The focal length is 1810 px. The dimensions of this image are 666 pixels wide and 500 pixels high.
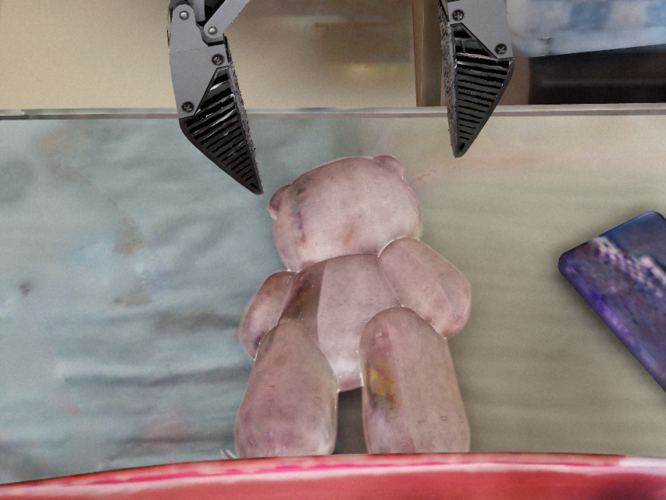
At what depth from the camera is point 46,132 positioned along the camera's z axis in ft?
2.893

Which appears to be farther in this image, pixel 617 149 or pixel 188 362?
pixel 617 149

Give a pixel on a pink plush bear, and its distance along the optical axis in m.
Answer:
(311,349), 0.745 m

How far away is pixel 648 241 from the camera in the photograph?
0.818m

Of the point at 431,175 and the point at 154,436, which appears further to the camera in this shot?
the point at 431,175

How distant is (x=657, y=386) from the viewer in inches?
30.63

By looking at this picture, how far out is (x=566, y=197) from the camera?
849mm

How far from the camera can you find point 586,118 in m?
0.883

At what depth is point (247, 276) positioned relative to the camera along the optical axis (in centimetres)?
82.1

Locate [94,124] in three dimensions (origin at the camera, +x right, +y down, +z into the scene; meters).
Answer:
(-0.116, -0.061, 0.885)

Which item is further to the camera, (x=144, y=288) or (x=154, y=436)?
(x=144, y=288)

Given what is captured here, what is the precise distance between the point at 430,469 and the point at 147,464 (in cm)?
18.5

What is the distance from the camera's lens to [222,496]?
61.6 cm

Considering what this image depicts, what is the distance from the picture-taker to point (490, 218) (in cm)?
84.2

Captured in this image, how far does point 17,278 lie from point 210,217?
9.3cm

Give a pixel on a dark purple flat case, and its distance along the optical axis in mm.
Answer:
(630, 295), 798 mm

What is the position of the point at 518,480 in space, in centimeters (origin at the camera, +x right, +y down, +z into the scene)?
(6.3, 7.8, 61.3)

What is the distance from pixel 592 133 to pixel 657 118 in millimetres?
34

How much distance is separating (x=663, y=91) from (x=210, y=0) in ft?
0.958
